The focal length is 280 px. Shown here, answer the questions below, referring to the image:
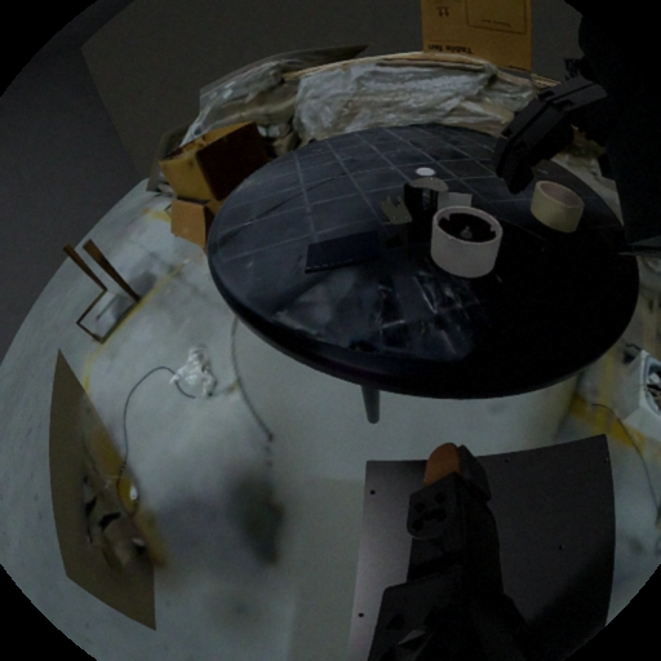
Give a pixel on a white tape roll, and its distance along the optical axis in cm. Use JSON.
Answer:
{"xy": [446, 247], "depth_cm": 28.1}

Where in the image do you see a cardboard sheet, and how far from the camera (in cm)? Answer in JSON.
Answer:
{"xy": [87, 460], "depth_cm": 95.0}

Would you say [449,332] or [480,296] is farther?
[480,296]

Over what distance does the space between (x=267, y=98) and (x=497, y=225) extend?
4.543 feet

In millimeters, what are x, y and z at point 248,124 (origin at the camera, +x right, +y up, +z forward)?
(-401, 1006, 1061)

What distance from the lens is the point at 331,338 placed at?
28.1 cm

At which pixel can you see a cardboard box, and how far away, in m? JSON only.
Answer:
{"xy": [227, 167], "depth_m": 1.113}

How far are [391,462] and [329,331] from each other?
0.309 m

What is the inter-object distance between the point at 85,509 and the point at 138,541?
0.438m

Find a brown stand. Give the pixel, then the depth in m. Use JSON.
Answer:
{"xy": [112, 273], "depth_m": 1.344}

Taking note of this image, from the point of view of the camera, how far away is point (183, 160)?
3.377 ft

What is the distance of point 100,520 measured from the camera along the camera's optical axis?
75.3cm

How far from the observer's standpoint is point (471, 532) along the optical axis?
60mm

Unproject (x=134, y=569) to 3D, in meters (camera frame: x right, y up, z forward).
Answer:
(-0.795, -0.974, 0.624)

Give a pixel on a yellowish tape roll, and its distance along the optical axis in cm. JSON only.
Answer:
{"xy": [558, 212], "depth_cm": 30.5}

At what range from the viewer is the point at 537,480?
0.360m

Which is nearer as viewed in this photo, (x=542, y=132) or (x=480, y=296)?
(x=542, y=132)

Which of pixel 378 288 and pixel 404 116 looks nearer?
pixel 378 288

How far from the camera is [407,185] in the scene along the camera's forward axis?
34.1cm

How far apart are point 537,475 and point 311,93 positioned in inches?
55.78

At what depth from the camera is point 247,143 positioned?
1121 millimetres

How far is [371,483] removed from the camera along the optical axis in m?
0.437
